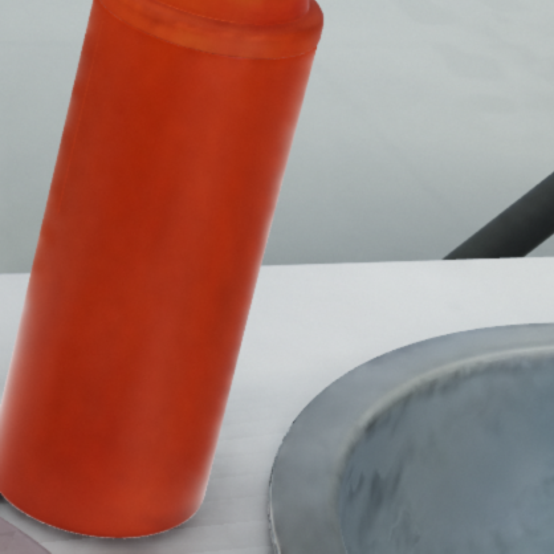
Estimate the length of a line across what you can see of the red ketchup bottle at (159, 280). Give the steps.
Physical size ≈ 3.4 cm
Endpoints: (35, 250), (251, 303)
Apparent size = √((251 − 35)² + (303 − 250)²) = 222 px
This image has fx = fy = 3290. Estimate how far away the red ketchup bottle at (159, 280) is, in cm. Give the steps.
Depth = focal length × physical size ÷ apparent size = 3290 × 3.4 ÷ 222 = 50.4 cm
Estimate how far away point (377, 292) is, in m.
0.614
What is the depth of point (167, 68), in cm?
48.8
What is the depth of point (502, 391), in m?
0.597
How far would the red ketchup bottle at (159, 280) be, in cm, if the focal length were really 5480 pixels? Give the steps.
Depth = focal length × physical size ÷ apparent size = 5480 × 3.4 ÷ 222 = 83.9 cm
